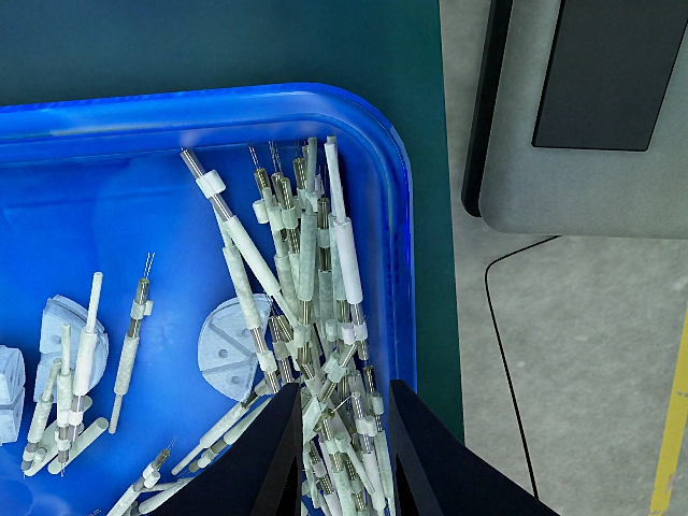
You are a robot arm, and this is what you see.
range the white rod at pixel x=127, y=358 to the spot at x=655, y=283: 105 cm.
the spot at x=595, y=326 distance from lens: 104 cm.
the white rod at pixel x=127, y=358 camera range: 18 cm.
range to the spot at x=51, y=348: 17 cm.
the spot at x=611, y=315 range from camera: 103 cm.
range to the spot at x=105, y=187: 16 cm.
